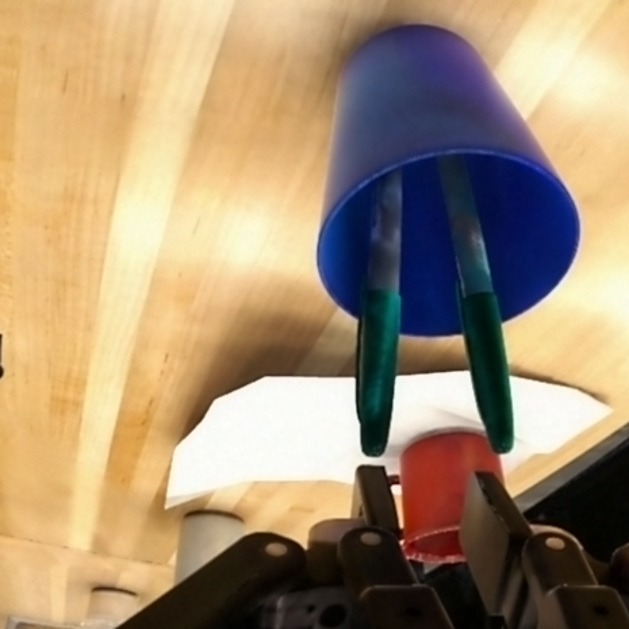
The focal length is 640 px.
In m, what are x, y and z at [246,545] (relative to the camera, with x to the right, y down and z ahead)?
(-0.012, 0.042, 0.110)

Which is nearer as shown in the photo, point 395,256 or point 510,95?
point 395,256

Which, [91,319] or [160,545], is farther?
[160,545]

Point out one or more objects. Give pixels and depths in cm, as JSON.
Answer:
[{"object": "green capped marker", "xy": [470, 272], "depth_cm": 21.0}]

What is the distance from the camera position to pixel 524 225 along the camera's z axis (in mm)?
216

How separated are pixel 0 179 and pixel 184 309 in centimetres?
12.8

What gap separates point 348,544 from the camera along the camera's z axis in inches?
4.48

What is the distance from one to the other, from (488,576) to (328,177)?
4.87 inches

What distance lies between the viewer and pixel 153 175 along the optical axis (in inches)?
11.05

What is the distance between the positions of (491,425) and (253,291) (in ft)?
0.598

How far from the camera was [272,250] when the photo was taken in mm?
322

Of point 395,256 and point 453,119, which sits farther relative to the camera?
point 395,256

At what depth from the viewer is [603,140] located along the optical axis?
10.33 inches

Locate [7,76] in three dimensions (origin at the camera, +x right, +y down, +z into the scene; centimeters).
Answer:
(-12.7, -10.2, 23.3)

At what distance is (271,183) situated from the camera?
0.286 meters

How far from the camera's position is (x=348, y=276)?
21.4 cm

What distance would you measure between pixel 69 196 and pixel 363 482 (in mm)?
215

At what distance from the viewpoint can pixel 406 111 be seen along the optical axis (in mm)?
175
